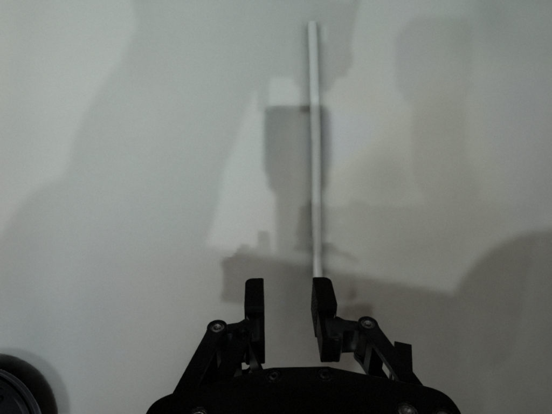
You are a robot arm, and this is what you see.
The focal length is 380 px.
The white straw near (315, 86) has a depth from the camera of 27.8 centimeters.
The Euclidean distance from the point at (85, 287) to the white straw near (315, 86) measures 21.8 centimeters.
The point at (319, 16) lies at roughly 28.9 centimeters from the camera.
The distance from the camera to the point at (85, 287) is 27.1 centimeters.
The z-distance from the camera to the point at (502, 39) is 29.4 centimeters.
